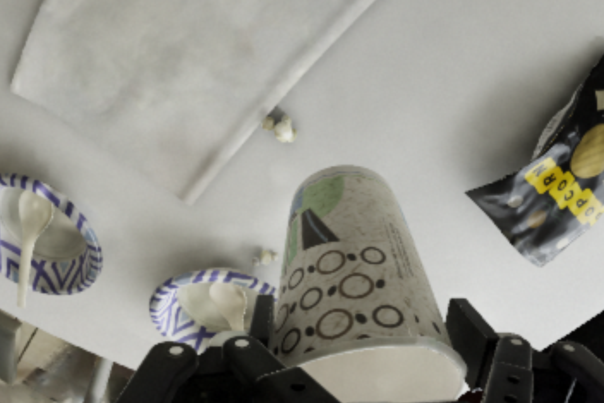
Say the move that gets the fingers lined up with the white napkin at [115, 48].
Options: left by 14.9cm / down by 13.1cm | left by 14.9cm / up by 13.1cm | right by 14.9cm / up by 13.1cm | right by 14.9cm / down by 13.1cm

left by 14.9cm / up by 13.1cm

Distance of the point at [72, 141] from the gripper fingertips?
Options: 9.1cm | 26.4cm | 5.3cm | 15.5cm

26.4cm

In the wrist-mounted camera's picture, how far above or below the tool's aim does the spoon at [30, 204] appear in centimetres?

up by 1.2cm

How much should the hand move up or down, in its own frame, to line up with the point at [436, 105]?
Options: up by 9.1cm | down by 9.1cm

up by 9.1cm

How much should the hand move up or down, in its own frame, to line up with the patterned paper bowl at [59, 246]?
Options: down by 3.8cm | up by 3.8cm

down by 3.8cm

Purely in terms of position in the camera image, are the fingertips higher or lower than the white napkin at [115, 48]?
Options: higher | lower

lower

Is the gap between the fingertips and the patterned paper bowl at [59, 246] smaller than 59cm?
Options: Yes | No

Yes

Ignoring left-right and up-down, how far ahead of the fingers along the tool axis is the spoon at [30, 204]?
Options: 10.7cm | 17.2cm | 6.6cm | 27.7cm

17.2cm

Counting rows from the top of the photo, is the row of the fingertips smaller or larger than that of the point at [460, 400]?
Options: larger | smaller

smaller

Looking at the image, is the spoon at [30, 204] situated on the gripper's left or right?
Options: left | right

left

